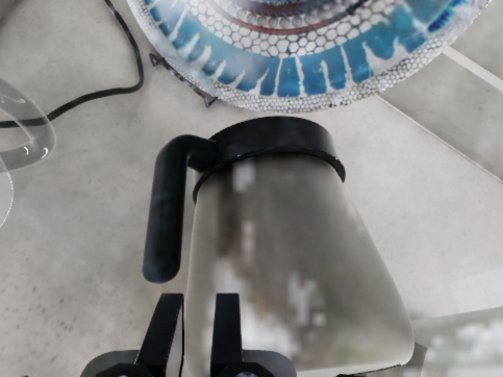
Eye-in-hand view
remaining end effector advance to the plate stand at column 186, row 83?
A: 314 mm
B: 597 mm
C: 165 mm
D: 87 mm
A
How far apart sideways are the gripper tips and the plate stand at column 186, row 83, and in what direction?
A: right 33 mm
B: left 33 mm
B
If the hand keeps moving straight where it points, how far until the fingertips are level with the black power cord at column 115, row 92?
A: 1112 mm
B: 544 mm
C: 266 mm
C
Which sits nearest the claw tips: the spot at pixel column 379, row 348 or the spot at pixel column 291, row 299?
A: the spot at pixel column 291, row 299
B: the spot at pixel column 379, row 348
A
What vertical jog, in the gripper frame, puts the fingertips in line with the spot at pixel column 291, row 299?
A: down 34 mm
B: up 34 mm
A
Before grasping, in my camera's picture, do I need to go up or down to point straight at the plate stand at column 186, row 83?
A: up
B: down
A
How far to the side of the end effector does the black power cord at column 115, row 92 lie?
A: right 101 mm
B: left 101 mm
B
